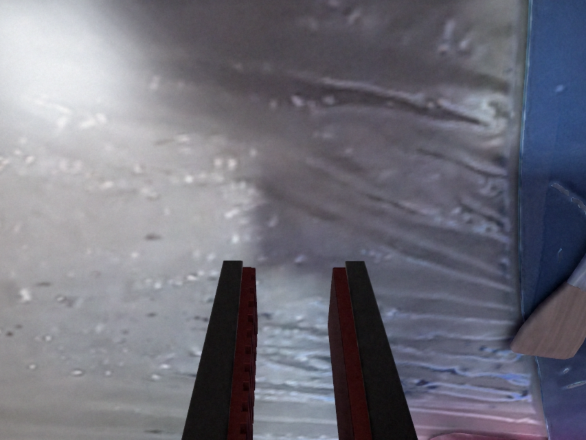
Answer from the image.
distance camera to the point at x=584, y=351: 0.196 m
more distant of the point at x=220, y=431 / the point at x=525, y=322: the point at x=525, y=322
camera range gap the point at x=555, y=209 over the point at x=556, y=58: 0.023 m
estimated depth of the point at x=565, y=20: 0.136 m
measured depth of the point at x=566, y=353: 0.187 m
